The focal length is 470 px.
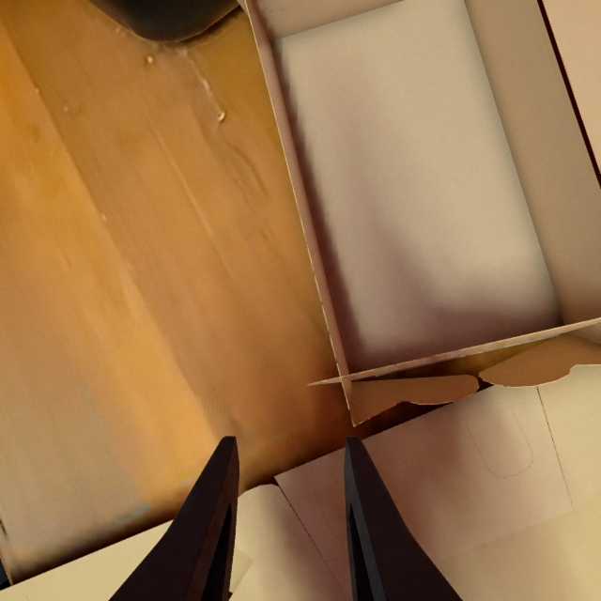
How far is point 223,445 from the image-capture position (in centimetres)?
11.2

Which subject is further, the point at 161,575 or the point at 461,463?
the point at 461,463

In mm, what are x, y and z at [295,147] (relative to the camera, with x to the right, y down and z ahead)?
(-2, -70, 217)

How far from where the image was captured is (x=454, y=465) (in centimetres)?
18.3

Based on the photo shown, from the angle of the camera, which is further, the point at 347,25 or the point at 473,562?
the point at 347,25

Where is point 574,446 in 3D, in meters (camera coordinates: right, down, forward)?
(0.103, 0.055, 0.176)

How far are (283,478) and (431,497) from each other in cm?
5.9

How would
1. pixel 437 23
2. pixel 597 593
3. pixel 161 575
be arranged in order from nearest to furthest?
pixel 161 575 → pixel 597 593 → pixel 437 23

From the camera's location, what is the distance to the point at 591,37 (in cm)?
15.9

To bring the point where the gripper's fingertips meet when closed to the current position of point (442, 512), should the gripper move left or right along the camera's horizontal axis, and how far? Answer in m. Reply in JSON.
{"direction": "right", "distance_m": 0.057}

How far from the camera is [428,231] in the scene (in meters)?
0.205

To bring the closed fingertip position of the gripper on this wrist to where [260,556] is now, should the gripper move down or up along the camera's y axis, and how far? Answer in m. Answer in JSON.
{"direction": "down", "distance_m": 0.065}

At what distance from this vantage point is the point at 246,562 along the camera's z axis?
0.192 metres

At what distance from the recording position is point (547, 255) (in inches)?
7.61

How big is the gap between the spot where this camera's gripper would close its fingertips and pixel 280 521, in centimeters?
8.6

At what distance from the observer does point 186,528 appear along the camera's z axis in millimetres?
86

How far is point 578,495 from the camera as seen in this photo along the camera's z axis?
0.174 meters

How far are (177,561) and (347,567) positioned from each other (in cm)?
12.8

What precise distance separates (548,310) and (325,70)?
14.5 centimetres

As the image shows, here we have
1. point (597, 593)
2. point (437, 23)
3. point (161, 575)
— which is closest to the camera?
point (161, 575)

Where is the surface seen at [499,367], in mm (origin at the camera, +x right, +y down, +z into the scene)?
(75, 25, 177)

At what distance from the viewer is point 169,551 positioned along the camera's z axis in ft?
0.265

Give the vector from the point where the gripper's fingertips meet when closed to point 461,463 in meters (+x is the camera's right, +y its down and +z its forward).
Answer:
(0.065, 0.025, 0.061)

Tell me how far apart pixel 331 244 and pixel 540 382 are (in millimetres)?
101

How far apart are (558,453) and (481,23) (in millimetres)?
178

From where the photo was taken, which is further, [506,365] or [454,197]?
[454,197]

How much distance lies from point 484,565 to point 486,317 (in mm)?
95
